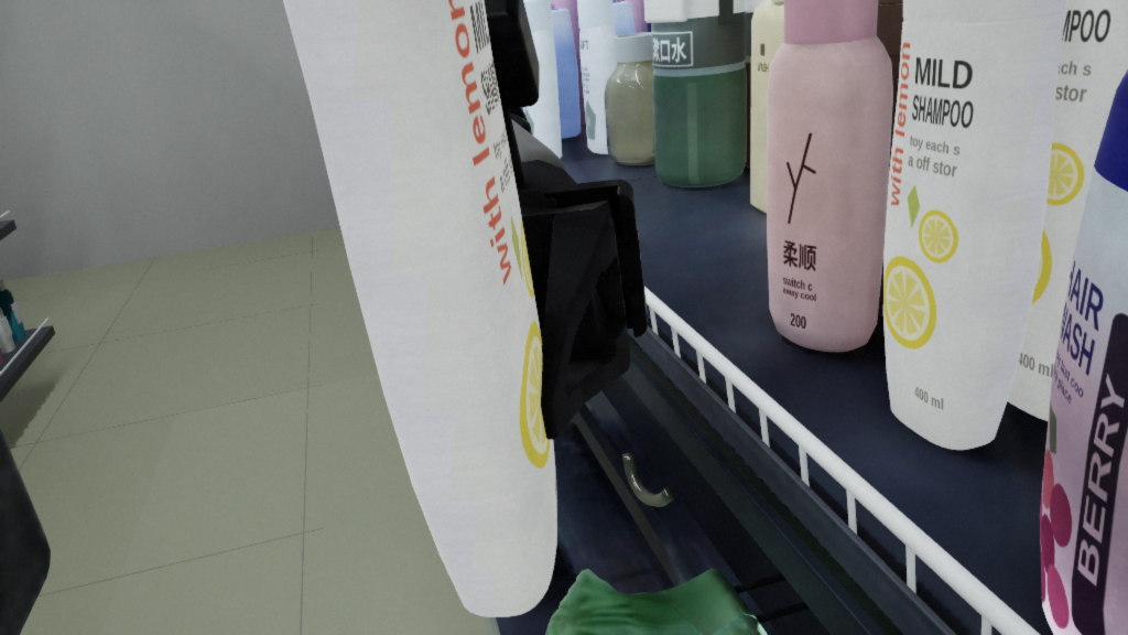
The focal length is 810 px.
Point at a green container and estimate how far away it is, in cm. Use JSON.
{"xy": [716, 58], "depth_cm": 69.9}
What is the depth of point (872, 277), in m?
0.40
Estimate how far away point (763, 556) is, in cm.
115.9
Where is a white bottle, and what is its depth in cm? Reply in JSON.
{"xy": [936, 243], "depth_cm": 30.0}
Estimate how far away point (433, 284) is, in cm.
19.6
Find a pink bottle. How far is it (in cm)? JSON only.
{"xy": [828, 201], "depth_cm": 38.2}
